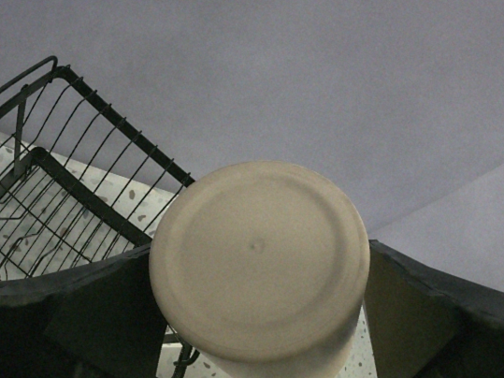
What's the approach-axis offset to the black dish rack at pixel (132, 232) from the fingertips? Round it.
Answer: 0.20 meters
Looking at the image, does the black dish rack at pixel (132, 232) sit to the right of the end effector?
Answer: nope
